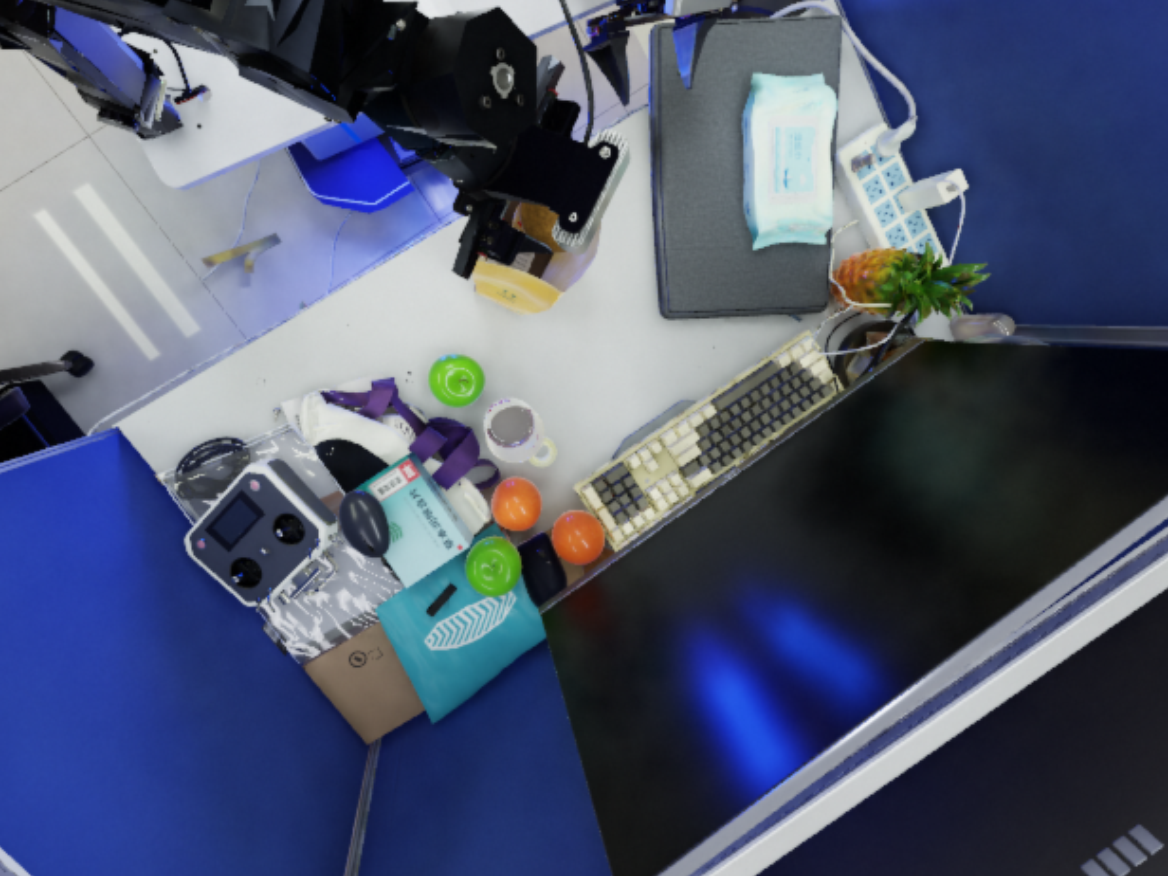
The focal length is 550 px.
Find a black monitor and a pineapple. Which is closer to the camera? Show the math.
Black monitor: pixel (776, 641), depth ~ 44.6 cm
Pineapple: pixel (909, 289), depth ~ 73.3 cm
Compare the depths: 44.6 < 73.3
Closer: black monitor
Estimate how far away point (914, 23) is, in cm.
73.5
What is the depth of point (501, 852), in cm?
57.1
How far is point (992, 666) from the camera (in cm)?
47.4
